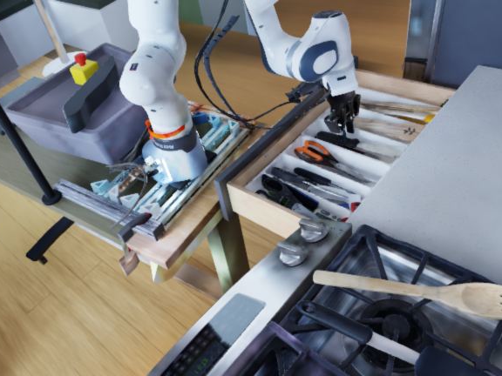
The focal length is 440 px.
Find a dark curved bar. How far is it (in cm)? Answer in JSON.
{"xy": [78, 112], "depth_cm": 119.7}
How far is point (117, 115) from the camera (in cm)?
124.9
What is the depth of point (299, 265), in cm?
81.9
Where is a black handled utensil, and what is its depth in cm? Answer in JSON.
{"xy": [362, 333], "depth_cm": 66.1}
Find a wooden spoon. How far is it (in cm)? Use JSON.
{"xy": [471, 300], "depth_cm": 68.0}
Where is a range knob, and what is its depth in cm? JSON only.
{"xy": [310, 230], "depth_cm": 85.9}
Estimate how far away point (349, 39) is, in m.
1.06
